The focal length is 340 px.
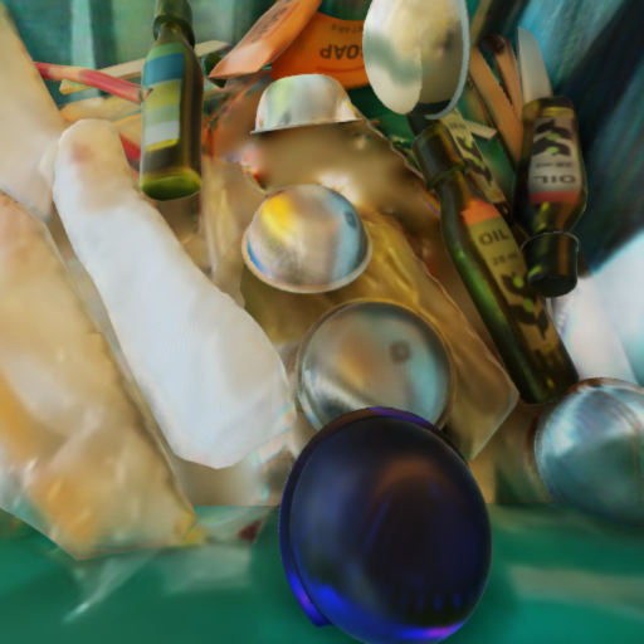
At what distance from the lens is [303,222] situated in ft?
0.42

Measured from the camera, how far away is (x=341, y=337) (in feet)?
0.35

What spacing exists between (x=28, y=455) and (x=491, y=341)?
0.18m

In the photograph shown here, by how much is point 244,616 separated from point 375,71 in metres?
0.19

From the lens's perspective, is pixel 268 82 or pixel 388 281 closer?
pixel 388 281

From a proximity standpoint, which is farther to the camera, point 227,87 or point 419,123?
point 227,87

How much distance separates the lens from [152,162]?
5.69 inches

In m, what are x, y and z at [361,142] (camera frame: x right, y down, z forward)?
(0.022, -0.097, 0.183)

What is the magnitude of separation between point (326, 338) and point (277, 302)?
0.05 meters

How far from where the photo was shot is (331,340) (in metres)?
0.11

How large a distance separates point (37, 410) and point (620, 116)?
0.27m

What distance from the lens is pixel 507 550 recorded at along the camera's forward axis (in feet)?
0.33

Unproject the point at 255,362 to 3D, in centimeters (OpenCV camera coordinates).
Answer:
(-2.0, 1.2, 9.9)

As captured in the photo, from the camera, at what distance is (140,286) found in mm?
125

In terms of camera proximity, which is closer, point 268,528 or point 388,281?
point 268,528

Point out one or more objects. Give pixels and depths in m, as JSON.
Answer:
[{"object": "soap packet", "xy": [283, 32], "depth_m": 0.166}, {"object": "navy bowl", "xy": [379, 483], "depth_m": 0.075}, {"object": "dark green bottle", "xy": [172, 48], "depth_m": 0.161}]

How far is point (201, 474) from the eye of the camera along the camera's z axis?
0.457 ft

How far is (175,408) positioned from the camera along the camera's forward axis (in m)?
0.11
